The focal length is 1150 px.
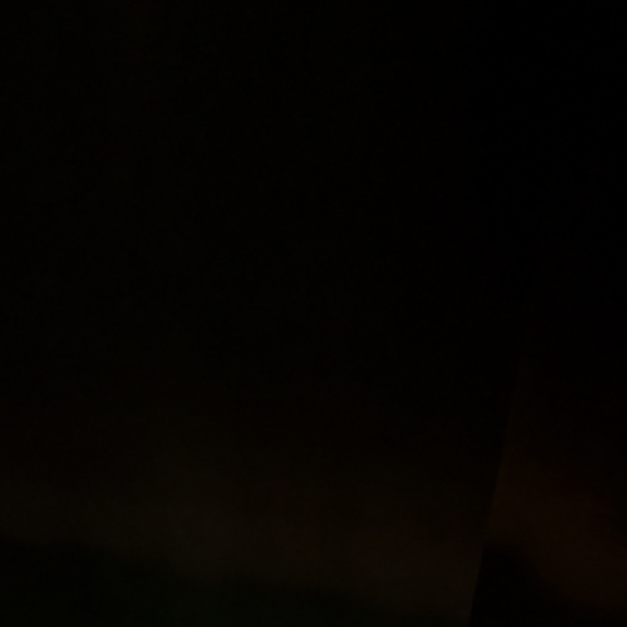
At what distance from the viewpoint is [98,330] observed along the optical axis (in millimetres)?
608

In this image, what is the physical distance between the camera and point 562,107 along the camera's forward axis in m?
0.539

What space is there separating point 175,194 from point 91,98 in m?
0.055

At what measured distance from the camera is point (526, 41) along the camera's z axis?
41.7cm

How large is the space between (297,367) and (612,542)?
0.253m

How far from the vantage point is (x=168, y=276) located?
562 millimetres

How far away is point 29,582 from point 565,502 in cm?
36.0

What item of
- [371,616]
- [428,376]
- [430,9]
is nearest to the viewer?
[430,9]

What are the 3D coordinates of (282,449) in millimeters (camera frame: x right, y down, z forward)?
(-16, 72, 610)

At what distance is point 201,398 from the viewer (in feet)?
1.979

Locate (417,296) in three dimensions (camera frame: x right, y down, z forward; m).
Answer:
(0.047, -0.008, 0.520)

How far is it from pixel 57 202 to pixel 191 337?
0.092m

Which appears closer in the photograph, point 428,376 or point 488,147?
point 488,147

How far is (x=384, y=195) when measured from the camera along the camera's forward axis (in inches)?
19.55

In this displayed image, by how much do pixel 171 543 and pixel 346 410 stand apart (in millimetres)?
178

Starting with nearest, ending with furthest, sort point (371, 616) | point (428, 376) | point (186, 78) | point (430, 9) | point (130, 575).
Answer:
1. point (430, 9)
2. point (186, 78)
3. point (428, 376)
4. point (371, 616)
5. point (130, 575)

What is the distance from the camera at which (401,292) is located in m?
0.524

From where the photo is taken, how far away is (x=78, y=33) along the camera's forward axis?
49.6 centimetres

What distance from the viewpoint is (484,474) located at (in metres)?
0.563

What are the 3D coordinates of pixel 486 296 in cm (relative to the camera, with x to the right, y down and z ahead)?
(7.6, -0.7, 50.0)

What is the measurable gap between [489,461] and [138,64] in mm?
247

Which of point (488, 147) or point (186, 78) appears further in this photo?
point (186, 78)

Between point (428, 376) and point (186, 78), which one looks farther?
point (428, 376)
